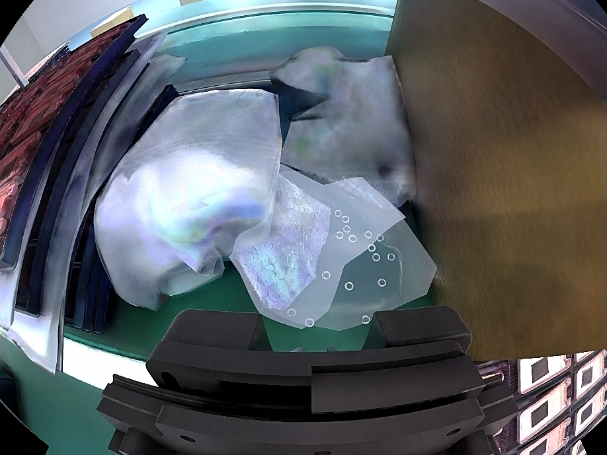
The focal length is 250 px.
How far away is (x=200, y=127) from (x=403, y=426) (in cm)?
17.1

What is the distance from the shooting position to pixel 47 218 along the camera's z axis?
0.135 m

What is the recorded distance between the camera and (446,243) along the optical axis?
0.190 meters

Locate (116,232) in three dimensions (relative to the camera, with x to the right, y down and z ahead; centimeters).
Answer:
(-15.0, 0.3, 16.4)

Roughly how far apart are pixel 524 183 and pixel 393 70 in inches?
8.90

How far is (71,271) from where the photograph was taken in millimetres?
160

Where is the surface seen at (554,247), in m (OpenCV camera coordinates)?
(0.122, 0.009, 0.079)

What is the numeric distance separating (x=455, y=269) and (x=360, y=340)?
103mm

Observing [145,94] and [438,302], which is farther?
[145,94]

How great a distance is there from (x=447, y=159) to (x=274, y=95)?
0.478 feet

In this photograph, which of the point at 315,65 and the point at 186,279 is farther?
the point at 315,65

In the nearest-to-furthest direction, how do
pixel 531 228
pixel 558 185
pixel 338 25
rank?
pixel 558 185
pixel 531 228
pixel 338 25

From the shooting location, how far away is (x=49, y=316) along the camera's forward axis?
0.373 ft

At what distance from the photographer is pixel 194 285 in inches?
9.03

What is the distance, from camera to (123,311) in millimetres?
219

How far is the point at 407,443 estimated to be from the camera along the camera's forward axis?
24 millimetres

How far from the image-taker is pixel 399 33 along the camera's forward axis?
22.7cm
